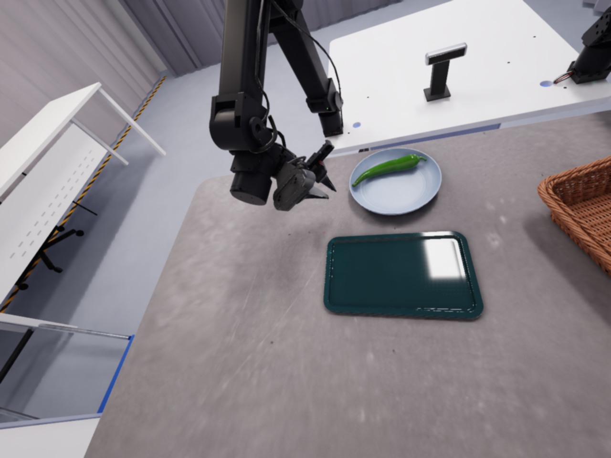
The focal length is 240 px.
Estimate how far the green chili pepper at (x=414, y=160) lies from the surface at (x=297, y=265) in the physical scene.
35.8 cm
Estimate how far the brown wicker basket at (x=600, y=255) lies from the dark teal tray at (x=396, y=288) in the physical scene.
27.8 cm
Estimate how far the surface at (x=321, y=206) lies from the surface at (x=227, y=270) in the physical scene.
28.1 cm
